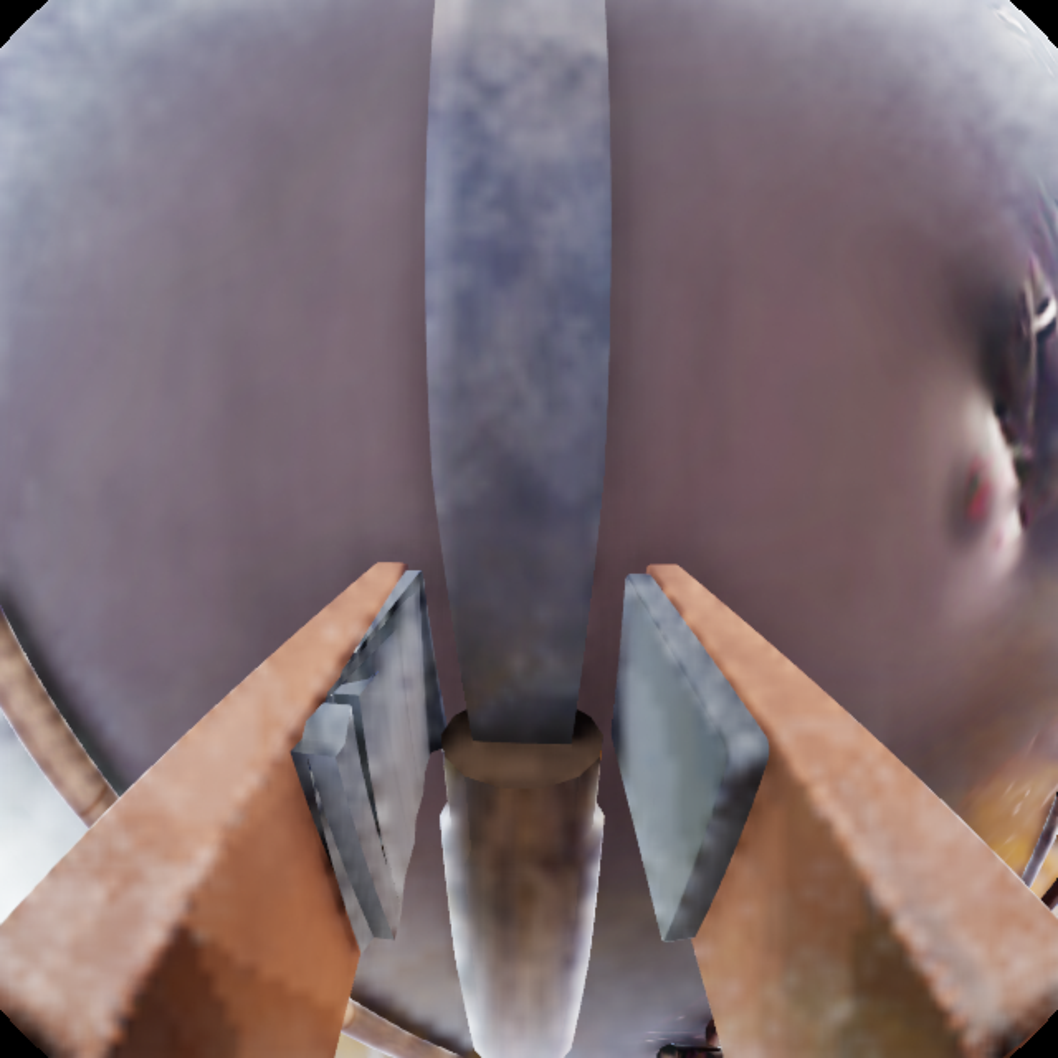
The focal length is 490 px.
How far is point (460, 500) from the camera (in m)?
0.055
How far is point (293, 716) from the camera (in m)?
0.028
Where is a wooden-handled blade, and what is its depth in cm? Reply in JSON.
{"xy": [526, 549], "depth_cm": 5.5}
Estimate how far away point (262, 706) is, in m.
0.029
